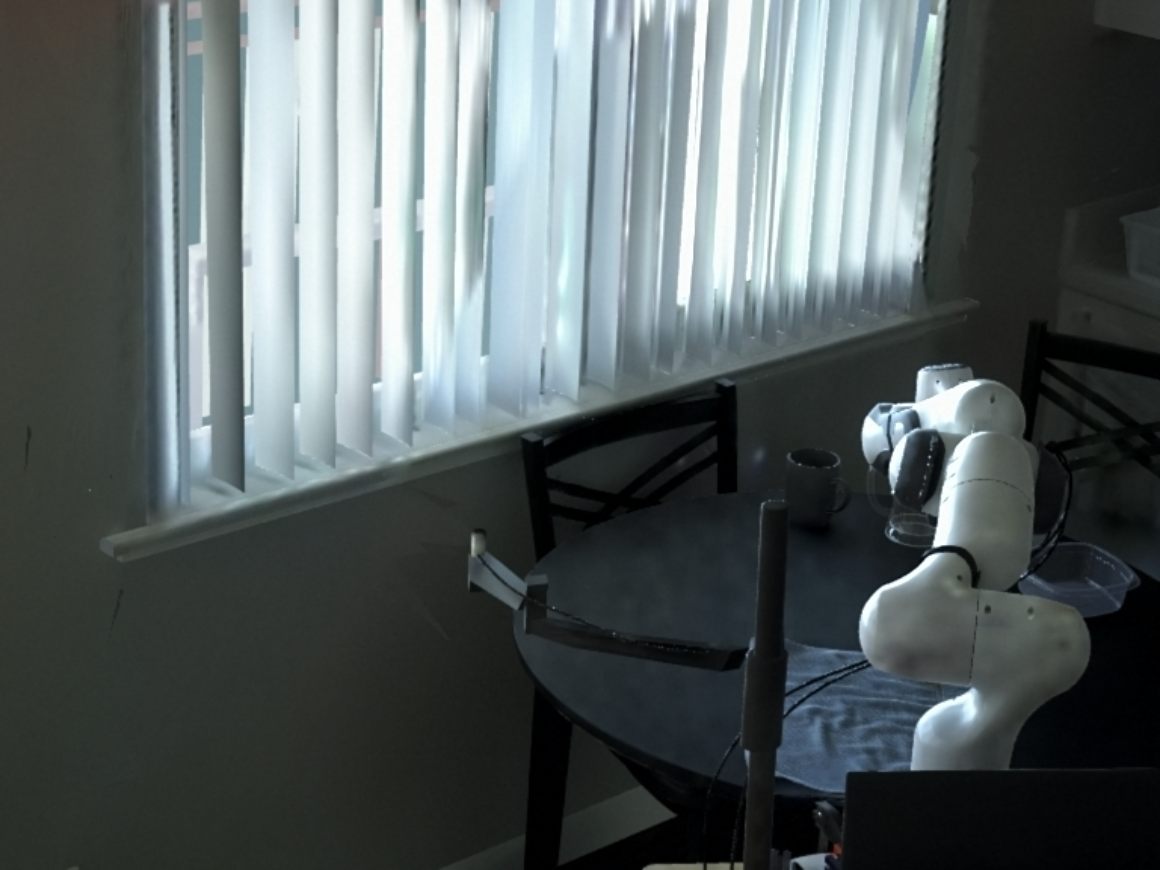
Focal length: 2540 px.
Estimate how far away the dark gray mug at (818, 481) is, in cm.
418.0
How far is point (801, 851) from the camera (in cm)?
460.2
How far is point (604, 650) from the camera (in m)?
2.682
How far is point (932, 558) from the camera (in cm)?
289.3
